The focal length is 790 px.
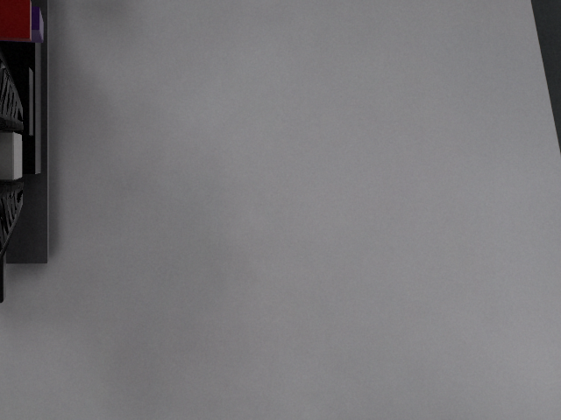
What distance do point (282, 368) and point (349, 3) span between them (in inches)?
7.71

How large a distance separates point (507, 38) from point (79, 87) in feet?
0.757

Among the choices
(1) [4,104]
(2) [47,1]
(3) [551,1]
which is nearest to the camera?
(1) [4,104]

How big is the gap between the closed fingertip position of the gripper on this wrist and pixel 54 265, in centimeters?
19.5

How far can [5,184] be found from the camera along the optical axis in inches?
7.62

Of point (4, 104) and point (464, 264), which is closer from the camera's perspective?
point (4, 104)

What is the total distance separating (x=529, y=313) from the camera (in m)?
0.449

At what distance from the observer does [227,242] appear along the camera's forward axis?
1.341 ft

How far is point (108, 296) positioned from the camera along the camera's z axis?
397mm

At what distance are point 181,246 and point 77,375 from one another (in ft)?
0.272

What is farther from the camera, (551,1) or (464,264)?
(551,1)

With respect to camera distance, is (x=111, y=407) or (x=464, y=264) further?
(x=464, y=264)

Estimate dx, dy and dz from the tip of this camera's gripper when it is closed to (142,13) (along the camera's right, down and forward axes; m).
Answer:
(0.003, -0.084, 0.189)

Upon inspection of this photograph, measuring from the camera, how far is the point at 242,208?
409mm

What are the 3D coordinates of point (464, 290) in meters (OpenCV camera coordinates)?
(0.101, 0.044, 0.440)

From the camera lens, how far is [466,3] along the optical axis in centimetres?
43.0

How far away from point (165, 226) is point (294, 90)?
0.318ft

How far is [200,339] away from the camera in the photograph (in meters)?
0.409

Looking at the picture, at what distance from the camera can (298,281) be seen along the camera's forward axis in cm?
41.8

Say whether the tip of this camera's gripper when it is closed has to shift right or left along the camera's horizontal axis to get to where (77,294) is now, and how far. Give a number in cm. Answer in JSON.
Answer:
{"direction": "left", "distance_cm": 3.0}

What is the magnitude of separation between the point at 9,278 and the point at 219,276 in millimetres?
104

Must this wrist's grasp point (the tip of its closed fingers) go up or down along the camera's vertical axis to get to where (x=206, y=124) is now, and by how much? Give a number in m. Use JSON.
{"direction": "up", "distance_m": 0.030}

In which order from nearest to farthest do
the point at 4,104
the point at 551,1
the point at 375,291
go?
the point at 4,104
the point at 375,291
the point at 551,1

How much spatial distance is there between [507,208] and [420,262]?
58 mm

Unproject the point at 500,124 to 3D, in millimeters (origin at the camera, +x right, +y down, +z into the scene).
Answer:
(121, -47, 439)

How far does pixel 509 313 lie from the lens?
0.447 metres

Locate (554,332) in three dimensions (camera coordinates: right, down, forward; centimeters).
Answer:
(15.5, 7.0, 45.4)
